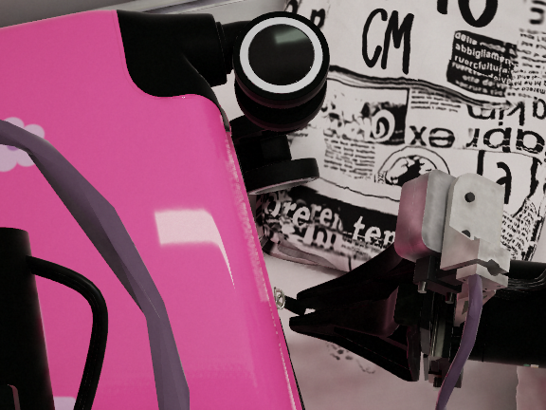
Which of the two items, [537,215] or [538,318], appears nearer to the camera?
[538,318]

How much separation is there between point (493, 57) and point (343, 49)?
0.11 metres

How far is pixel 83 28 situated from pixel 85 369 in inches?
12.72

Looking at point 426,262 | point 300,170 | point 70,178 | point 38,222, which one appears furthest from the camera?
point 300,170

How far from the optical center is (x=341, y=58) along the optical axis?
2.808ft

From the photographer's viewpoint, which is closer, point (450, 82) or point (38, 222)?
point (38, 222)

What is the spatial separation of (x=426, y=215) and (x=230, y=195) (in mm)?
111

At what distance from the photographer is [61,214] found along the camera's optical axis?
614 millimetres

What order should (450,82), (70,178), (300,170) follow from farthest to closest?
1. (450,82)
2. (300,170)
3. (70,178)

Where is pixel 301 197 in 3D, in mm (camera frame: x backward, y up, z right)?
(-835, 5, 20)

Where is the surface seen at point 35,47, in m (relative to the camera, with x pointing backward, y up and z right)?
(-0.660, 0.084, -0.127)

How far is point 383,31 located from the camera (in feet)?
2.83

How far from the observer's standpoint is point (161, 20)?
67.2 cm

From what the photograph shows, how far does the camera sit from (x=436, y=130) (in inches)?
32.87

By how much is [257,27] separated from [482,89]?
23.7 centimetres

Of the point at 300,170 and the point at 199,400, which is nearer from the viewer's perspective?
the point at 199,400

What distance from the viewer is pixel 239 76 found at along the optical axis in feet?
2.17

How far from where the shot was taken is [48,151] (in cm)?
32.3

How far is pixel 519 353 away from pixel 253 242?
0.497 ft

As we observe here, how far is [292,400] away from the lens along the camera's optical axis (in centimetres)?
59.9

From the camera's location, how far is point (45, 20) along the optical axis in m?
0.67

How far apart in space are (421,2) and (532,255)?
198 mm

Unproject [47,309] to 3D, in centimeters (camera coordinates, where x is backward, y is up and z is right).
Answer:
(-59.3, -5.0, -10.8)
